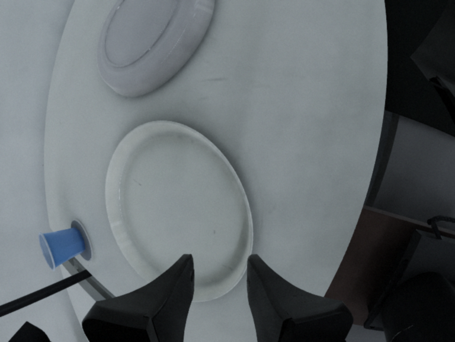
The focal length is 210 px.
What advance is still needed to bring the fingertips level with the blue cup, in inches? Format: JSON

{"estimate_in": 5.6}

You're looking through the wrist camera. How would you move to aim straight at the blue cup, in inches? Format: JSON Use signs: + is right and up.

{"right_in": -10.5, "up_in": -3.7}

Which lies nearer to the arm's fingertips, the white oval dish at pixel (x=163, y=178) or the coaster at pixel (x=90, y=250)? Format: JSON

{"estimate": "white oval dish"}

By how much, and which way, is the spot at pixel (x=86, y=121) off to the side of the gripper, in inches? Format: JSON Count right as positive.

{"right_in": -8.2}

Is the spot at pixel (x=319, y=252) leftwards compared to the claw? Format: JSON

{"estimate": false}

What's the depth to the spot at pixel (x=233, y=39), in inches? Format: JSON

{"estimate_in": 6.4}

